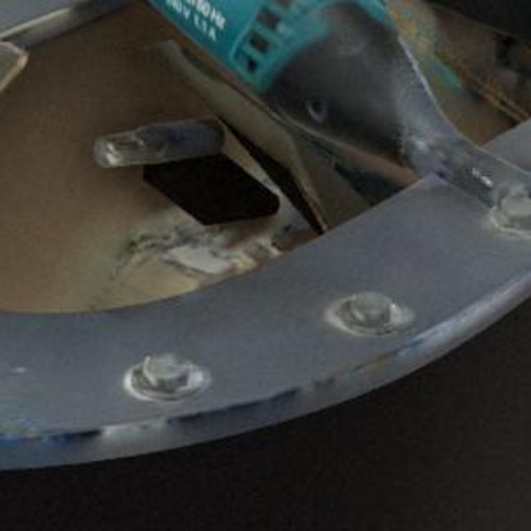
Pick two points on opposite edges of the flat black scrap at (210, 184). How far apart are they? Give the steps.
Physical size ≈ 2.4 cm
Opposite edges: (206, 155), (217, 223)
Size in the image = sqrt((217 - 206)^2 + (223 - 155)^2) = 69 px
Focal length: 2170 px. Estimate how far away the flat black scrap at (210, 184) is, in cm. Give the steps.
Distance = focal length * physical size / size in the image = 2170 * 2.4 / 69 = 75.5 cm
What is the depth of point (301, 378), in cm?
53.0
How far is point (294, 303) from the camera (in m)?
0.559
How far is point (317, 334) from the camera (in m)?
0.547
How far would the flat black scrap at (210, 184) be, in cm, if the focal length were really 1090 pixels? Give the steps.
Distance = focal length * physical size / size in the image = 1090 * 2.4 / 69 = 37.9 cm
